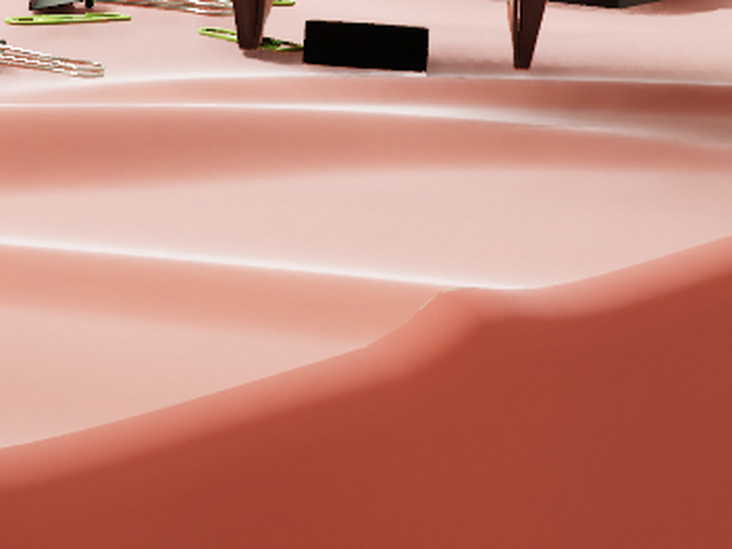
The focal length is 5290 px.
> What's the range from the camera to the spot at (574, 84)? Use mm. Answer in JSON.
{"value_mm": 1023}
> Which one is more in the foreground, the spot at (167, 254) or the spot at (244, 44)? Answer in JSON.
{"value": "spot at (167, 254)"}
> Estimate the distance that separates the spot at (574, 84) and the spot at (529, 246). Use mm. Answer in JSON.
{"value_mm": 183}
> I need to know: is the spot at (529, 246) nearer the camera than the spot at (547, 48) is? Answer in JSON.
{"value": true}
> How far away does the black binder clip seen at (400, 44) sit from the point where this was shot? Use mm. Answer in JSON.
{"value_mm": 1044}
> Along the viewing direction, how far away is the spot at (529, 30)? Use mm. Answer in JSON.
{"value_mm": 1054}
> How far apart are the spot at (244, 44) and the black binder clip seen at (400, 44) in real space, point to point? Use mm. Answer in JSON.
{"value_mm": 35}
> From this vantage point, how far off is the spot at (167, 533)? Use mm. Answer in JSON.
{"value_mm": 680}
